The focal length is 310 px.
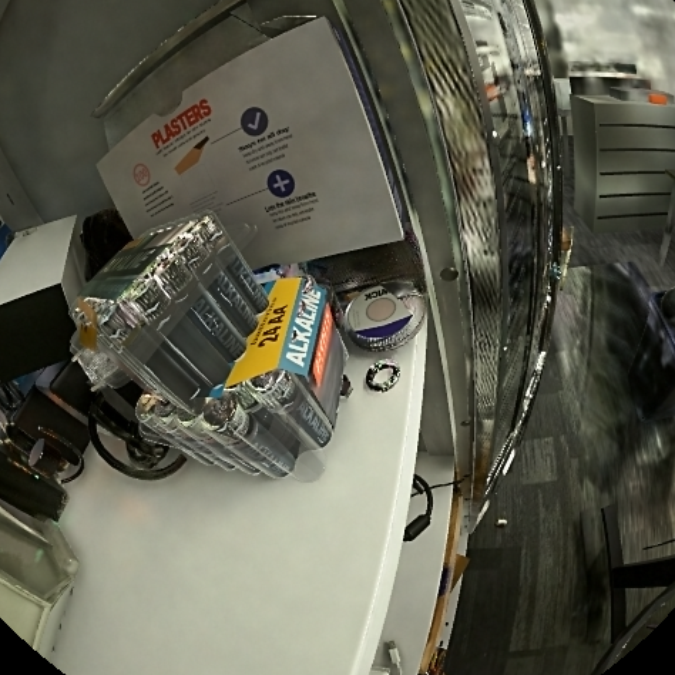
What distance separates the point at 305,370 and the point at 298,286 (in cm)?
3.9

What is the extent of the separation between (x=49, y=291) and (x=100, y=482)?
0.437 ft

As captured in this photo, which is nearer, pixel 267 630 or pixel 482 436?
pixel 267 630

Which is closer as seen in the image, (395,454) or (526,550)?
(395,454)

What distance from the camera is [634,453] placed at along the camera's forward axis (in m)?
0.936

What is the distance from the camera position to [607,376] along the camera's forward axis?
1234 mm

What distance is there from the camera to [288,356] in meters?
0.101

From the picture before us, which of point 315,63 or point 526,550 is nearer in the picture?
point 315,63

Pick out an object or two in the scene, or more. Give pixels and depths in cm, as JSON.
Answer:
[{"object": "battery pack", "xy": [161, 278], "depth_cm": 8.1}, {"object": "cabinet door", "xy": [490, 2], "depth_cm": 11.2}, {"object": "white package", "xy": [314, 177], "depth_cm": 11.5}, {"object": "battery packs", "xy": [286, 433], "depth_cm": 9.4}, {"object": "black adapter", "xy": [34, 497], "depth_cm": 12.7}]

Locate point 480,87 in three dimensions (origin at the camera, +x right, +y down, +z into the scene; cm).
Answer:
(5.5, -9.2, 8.2)

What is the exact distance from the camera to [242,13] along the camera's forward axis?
0.278ft

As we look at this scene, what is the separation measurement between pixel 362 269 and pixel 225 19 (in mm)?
158

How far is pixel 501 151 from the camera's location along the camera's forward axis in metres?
0.156

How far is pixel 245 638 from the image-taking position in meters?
0.079

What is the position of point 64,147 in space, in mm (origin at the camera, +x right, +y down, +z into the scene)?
(-235, -154, 159)

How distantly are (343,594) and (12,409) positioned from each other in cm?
23.0

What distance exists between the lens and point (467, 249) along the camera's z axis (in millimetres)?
143

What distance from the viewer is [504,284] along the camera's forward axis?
0.491 feet
